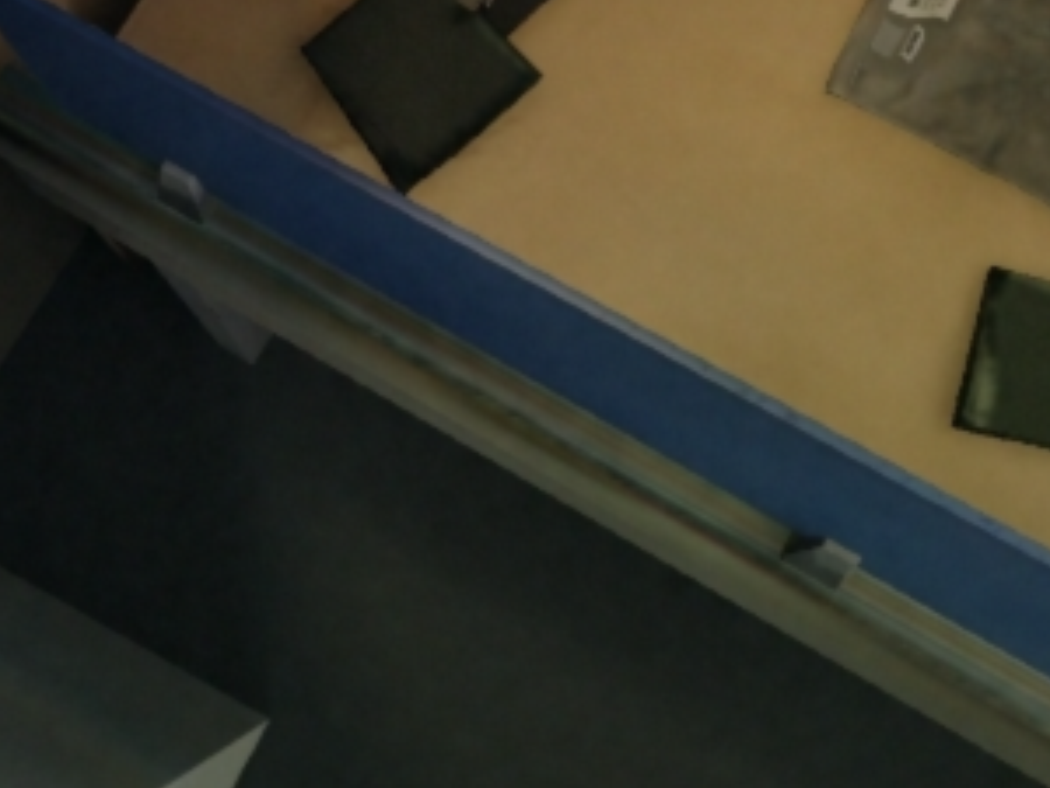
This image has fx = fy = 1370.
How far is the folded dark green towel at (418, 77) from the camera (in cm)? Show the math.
Physical size ≈ 17.3 cm
Edge pixels: (352, 3), (474, 139)
Size in pixels = √((474 − 352)² + (139 − 3)²) = 183 px
Distance from the camera = focal length × physical size / size in pixels = 1370 × 17.3 / 183 = 129.5 cm
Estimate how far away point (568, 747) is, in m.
1.833
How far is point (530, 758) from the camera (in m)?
1.834
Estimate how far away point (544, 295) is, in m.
0.843
